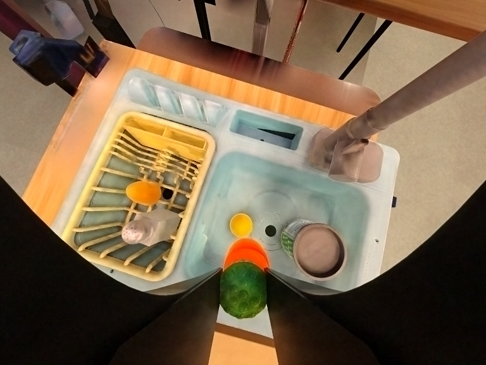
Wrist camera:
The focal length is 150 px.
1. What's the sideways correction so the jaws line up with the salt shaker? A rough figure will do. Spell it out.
left ten centimetres
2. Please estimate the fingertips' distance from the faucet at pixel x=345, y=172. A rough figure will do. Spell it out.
thirteen centimetres
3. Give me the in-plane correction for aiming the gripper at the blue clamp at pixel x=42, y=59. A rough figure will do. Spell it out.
left thirty centimetres and up twenty centimetres
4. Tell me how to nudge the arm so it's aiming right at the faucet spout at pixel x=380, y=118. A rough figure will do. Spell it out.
right eleven centimetres and up ten centimetres
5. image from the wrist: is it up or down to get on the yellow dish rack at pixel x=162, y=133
up
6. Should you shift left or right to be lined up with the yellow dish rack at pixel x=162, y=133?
left
